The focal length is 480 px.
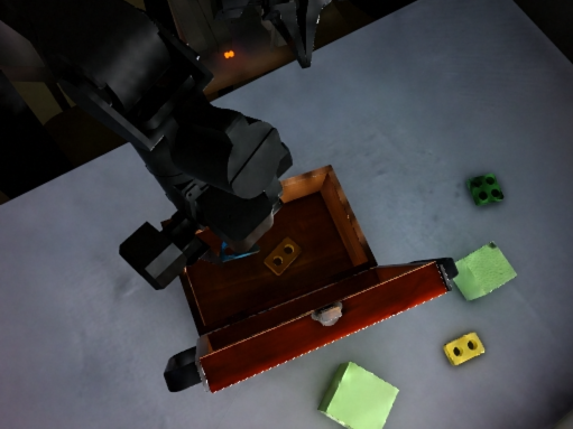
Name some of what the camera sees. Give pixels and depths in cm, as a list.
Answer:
- wooden box (336, 290): 53.2 cm
- green cube (372, 400): 50.9 cm
- green block (477, 268): 58.0 cm

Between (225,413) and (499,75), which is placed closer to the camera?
(225,413)

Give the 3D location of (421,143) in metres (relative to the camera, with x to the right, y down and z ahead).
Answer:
(0.195, -0.103, 0.694)

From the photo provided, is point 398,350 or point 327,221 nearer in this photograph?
point 398,350

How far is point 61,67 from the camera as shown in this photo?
0.319 meters

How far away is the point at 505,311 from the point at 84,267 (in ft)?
1.759

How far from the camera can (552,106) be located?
0.738 metres

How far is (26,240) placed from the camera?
594mm

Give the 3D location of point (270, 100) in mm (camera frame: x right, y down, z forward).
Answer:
(-23, -167, 696)

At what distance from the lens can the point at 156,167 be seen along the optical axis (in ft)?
1.285

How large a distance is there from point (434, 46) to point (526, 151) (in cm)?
21.7

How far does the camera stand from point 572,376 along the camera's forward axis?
0.598 metres

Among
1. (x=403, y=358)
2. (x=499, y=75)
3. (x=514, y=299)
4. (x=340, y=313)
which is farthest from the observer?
(x=499, y=75)

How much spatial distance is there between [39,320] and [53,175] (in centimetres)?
57.0

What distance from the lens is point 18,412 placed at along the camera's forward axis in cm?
52.8

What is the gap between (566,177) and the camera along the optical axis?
27.42 inches

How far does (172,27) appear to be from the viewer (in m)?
1.079

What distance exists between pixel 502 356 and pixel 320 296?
0.260 meters
